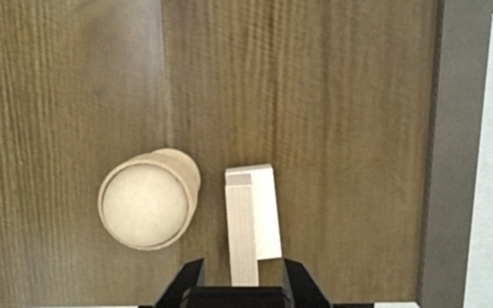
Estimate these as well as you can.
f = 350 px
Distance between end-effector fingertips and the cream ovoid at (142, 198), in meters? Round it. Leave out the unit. 0.06
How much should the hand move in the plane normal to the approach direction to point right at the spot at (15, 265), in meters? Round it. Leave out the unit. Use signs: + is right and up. -0.16, -0.03
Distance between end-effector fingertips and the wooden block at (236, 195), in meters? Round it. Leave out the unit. 0.05
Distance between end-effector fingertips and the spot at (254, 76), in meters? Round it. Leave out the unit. 0.13
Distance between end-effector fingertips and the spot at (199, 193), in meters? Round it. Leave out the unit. 0.09
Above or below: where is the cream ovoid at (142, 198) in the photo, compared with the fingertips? above
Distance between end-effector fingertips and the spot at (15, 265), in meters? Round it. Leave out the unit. 0.18
